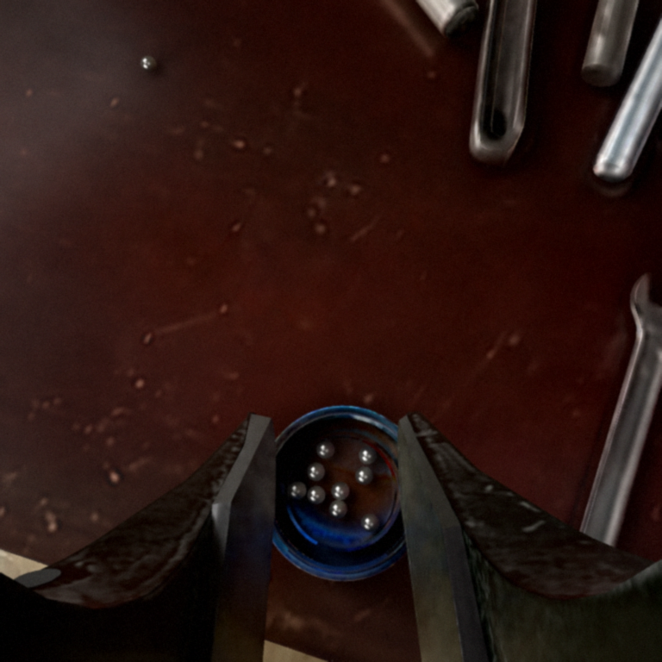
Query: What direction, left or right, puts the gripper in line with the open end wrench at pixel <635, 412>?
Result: Right
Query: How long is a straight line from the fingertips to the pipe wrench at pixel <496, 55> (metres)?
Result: ~0.123 m
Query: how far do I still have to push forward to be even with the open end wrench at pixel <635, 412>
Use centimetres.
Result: ~2.6 cm
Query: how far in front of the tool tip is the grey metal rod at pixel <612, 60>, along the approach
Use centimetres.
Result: ~10.9 cm
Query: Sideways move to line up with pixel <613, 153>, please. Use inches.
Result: Right by 3.1 in
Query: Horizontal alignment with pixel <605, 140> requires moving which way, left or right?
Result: Right
